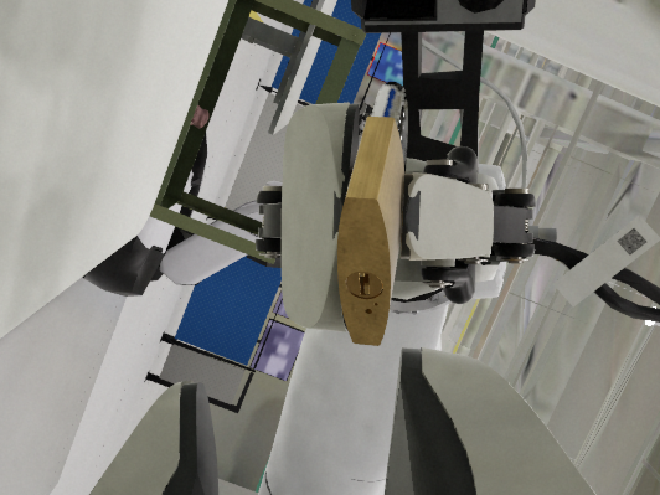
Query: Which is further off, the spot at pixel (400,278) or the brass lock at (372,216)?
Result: The spot at pixel (400,278) is deeper.
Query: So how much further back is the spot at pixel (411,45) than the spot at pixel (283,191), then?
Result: 0.078 m, approximately.
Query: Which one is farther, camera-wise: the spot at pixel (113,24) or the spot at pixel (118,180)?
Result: My answer is the spot at pixel (118,180).
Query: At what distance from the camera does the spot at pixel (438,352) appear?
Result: About 0.084 m.
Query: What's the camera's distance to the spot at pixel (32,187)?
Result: Looks like 0.387 m.
